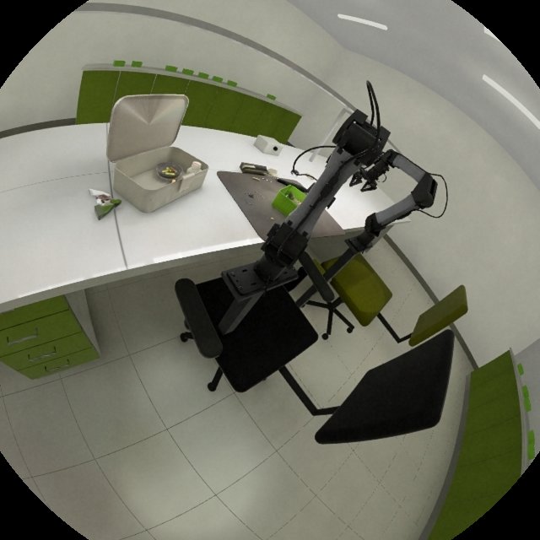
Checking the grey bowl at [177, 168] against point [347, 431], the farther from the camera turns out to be the grey bowl at [177, 168].
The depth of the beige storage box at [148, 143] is 557 millimeters.
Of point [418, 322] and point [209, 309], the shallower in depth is point [209, 309].
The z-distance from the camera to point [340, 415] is 552 millimeters.
